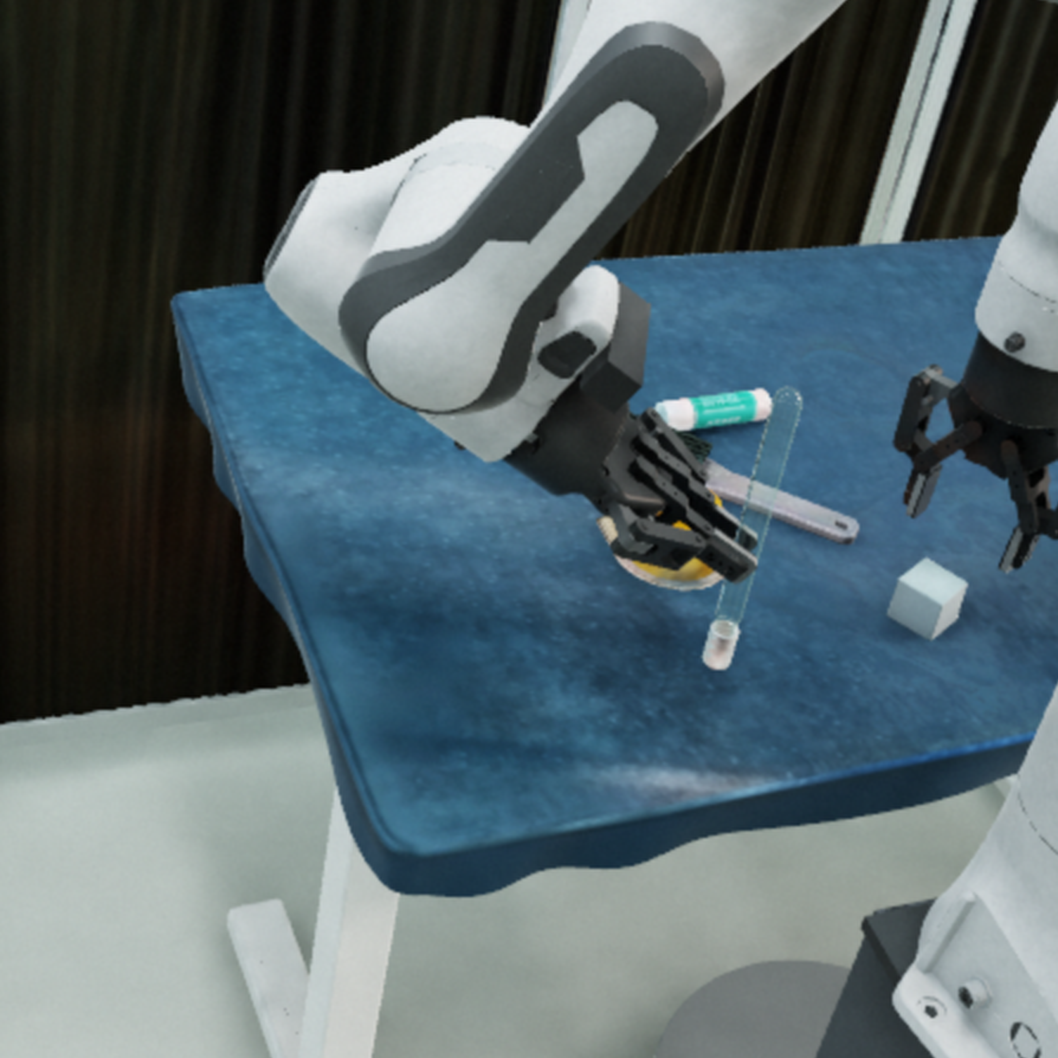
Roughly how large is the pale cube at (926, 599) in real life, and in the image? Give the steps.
Real size: about 4.8 cm
Edge pixels: (909, 629), (944, 570)
Apparent size = sqrt((944 - 909)^2 + (629 - 570)^2) = 69 px
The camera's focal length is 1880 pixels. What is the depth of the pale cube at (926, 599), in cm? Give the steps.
Distance = focal length * real size / apparent size = 1880 * 4.8 / 69 = 130.8 cm
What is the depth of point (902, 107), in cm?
219.6
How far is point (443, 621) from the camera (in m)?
1.23
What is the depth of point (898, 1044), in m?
1.10
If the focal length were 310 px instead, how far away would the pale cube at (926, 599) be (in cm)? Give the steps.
Distance = focal length * real size / apparent size = 310 * 4.8 / 69 = 21.6 cm
